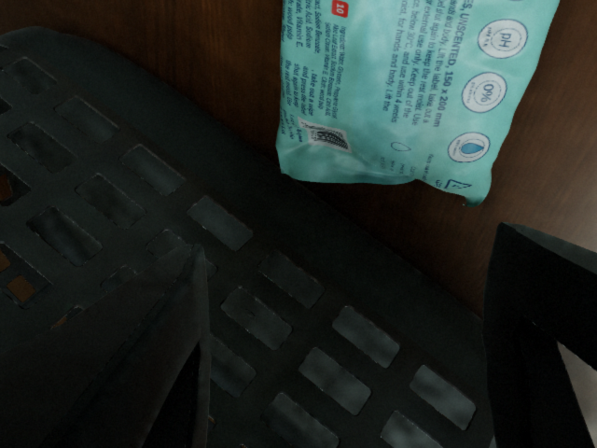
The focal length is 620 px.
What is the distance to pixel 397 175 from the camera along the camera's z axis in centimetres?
22.9

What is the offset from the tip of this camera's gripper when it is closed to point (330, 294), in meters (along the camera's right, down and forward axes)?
(0.005, 0.020, 0.143)

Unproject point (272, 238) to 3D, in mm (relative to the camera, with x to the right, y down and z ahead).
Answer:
(-10, 6, 248)

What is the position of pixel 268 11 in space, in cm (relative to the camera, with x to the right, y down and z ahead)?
(-1.1, -8.0, 23.1)

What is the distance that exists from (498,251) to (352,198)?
0.182m

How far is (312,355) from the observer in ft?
1.113

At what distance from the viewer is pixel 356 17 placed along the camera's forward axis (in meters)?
0.165

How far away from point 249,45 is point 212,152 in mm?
48

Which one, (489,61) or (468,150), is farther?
(468,150)

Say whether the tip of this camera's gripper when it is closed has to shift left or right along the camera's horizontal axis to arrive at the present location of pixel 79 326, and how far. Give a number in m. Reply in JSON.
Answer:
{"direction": "left", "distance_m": 0.028}

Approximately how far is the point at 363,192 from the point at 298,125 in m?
0.068

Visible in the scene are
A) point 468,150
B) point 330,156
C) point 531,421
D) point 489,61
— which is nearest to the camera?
point 531,421

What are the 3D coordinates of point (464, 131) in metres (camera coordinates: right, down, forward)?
(0.050, -0.028, 0.185)

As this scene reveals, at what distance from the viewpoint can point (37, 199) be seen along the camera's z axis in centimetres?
22.8

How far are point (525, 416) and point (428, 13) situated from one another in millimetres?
114

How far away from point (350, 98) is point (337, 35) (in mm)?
20

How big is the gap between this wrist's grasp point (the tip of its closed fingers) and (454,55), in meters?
0.097

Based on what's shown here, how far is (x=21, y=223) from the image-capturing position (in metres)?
0.221

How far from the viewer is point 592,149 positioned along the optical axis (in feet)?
0.616

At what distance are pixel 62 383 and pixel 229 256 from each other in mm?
192

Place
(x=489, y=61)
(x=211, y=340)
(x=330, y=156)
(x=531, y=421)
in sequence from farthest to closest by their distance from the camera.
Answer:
(x=211, y=340)
(x=330, y=156)
(x=489, y=61)
(x=531, y=421)

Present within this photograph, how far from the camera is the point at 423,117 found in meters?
0.182

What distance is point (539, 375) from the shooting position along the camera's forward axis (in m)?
0.083

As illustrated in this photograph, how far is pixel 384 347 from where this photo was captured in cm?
28.5

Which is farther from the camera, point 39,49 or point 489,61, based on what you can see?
point 39,49

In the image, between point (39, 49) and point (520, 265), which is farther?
point (39, 49)

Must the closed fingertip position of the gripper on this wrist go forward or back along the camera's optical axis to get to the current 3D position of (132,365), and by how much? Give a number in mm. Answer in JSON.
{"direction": "back", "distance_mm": 45}
